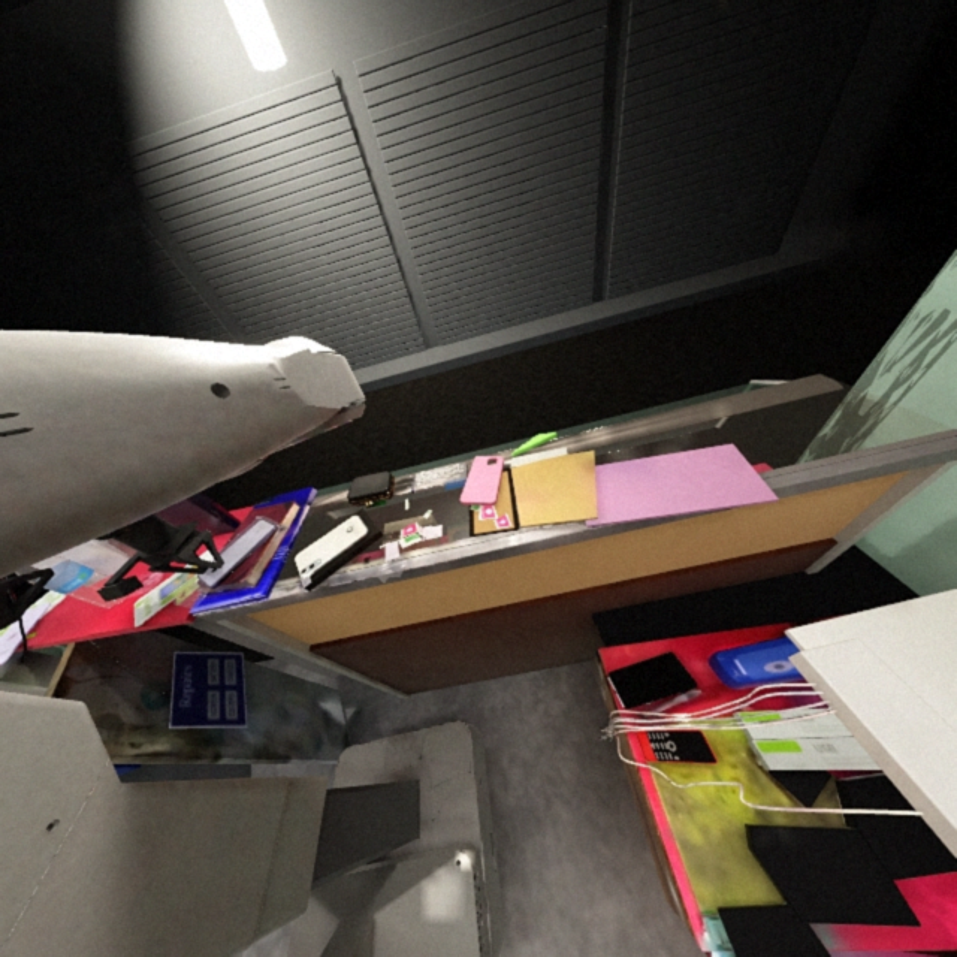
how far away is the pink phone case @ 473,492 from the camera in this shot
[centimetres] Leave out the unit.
62.3

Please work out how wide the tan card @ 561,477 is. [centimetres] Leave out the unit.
16.3

